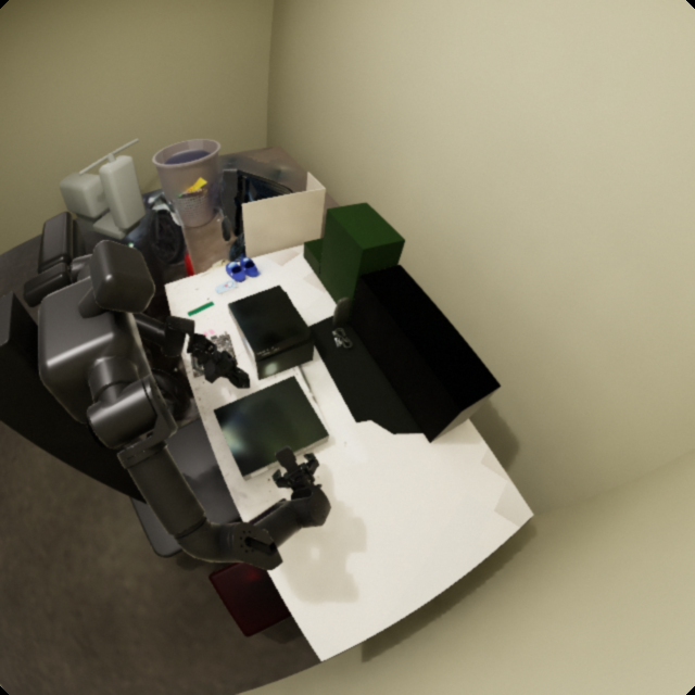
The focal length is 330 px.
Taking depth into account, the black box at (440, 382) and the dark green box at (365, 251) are 54.5 cm apart.
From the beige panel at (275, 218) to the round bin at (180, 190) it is 69.2 cm.
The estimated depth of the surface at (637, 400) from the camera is 101.8 cm.
